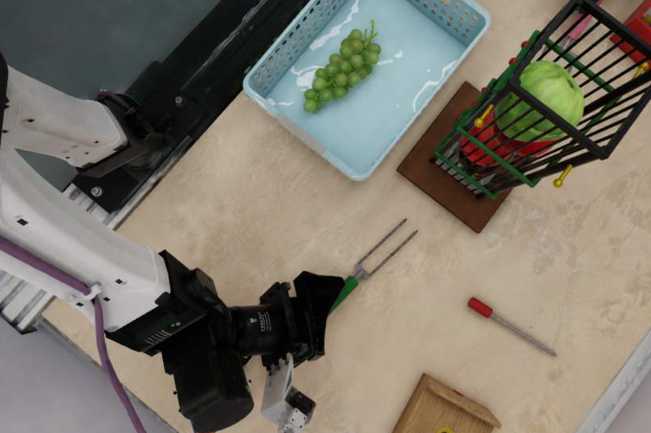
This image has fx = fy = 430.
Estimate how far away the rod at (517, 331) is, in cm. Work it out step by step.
True size ≈ 15.5 cm
Edge pixels: (468, 300), (557, 356)
Size in the image = sqrt((557 - 468)^2 + (356 - 300)^2) = 105 px
Depth = focal length * true size / size in the image = 430 * 15.5 / 105 = 63.5 cm
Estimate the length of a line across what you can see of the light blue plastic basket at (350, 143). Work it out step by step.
True size ≈ 21.2 cm
Edge pixels: (306, 4), (428, 103)
Size in the image = sqrt((428 - 306)^2 + (103 - 4)^2) = 157 px
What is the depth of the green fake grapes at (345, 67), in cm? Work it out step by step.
True size ≈ 13.9 cm
Edge pixels: (304, 109), (370, 43)
Size in the image = sqrt((370 - 304)^2 + (109 - 43)^2) = 93 px
Depth = focal length * true size / size in the image = 430 * 13.9 / 93 = 64.3 cm
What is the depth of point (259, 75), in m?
0.59
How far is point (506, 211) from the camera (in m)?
0.66
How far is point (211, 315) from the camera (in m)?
0.43
